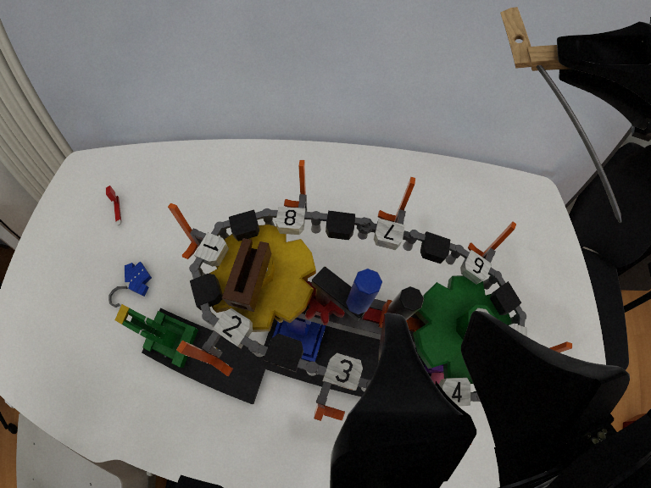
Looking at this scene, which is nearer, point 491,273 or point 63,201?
point 491,273

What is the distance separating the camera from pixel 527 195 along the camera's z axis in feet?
1.555

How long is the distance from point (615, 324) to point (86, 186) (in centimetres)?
158.9

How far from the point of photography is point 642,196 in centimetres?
51.9

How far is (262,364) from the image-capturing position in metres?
0.313

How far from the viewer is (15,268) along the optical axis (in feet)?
1.168

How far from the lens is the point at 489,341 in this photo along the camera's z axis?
0.300 feet

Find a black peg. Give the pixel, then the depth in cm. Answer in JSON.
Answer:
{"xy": [406, 303], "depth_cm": 17.4}

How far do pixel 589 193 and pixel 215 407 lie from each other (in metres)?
0.974

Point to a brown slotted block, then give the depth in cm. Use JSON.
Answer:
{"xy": [247, 264], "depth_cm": 19.9}

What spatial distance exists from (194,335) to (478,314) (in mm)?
324

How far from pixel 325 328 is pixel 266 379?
3.75 inches

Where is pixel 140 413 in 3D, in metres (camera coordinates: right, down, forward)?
(-0.239, 0.218, 0.274)

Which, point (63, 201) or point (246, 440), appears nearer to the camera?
point (246, 440)

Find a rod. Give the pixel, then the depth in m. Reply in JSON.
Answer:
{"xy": [527, 58], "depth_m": 0.135}

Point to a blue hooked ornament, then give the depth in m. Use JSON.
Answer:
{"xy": [136, 277], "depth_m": 0.360}

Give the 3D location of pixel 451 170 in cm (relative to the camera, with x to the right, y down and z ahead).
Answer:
(23.4, -13.6, 49.1)

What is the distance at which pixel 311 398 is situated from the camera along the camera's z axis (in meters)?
0.303

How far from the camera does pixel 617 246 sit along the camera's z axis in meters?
0.659

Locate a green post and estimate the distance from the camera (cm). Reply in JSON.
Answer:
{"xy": [153, 331], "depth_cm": 26.7}

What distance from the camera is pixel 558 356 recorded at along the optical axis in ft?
0.205

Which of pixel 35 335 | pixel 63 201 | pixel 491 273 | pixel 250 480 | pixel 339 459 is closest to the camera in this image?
pixel 339 459

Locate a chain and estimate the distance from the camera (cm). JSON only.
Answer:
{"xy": [344, 366], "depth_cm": 17.1}
